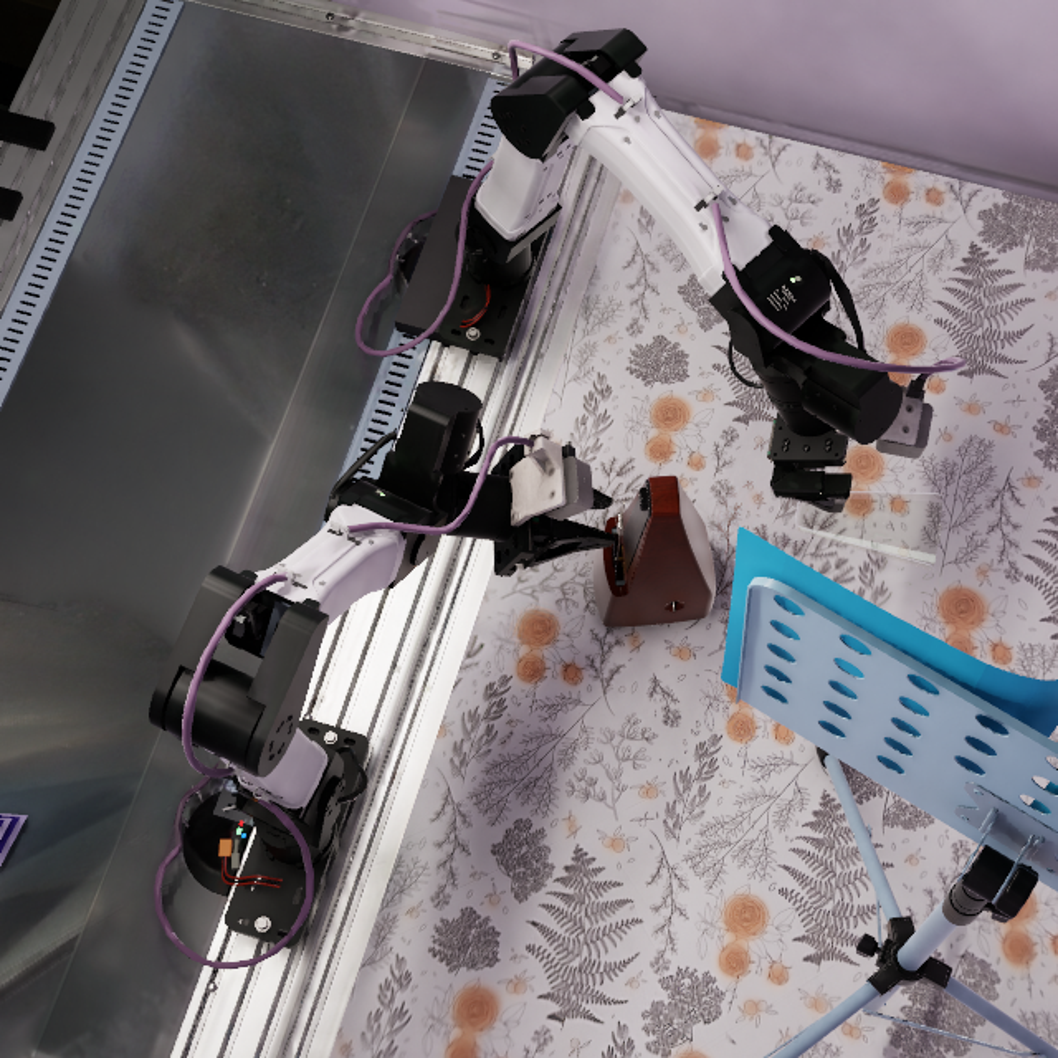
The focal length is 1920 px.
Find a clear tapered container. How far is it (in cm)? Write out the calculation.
Pixel: (906, 528)
Edge pixels: (795, 523), (942, 531)
Size in pixels = sqrt((942 - 795)^2 + (531 - 523)^2) = 147 px
Physical size ≈ 13.9 cm
Depth = focal length * physical size / size in pixels = 1920 * 13.9 / 147 = 181.6 cm
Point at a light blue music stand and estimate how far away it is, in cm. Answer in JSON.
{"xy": [951, 711], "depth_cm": 107.6}
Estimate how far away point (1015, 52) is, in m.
1.847
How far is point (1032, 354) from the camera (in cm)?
191.9
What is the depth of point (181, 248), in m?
1.988
